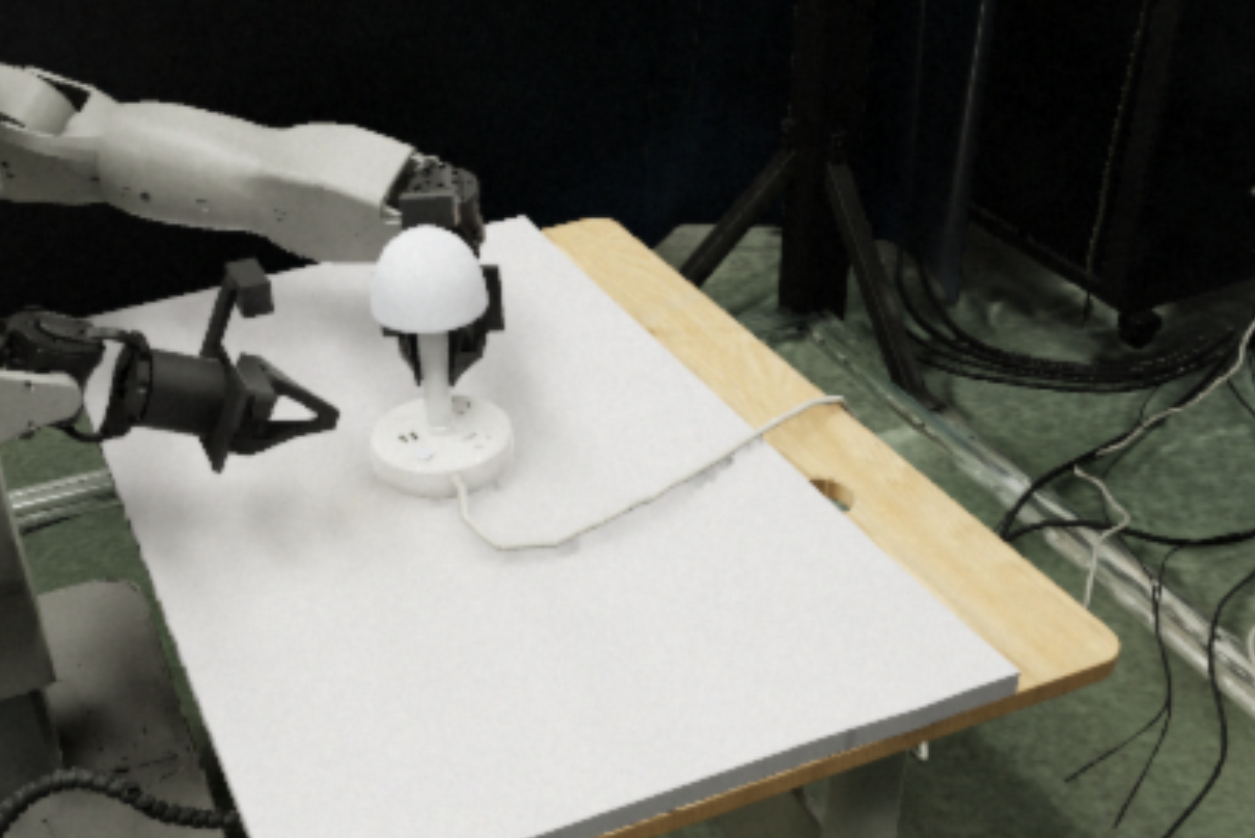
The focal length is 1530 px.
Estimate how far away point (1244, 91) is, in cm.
224.3
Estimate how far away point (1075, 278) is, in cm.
246.8
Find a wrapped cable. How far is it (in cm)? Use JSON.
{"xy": [26, 795], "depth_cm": 106.1}
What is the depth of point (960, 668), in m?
0.997
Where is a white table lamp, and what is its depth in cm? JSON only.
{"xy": [409, 462], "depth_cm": 119.2}
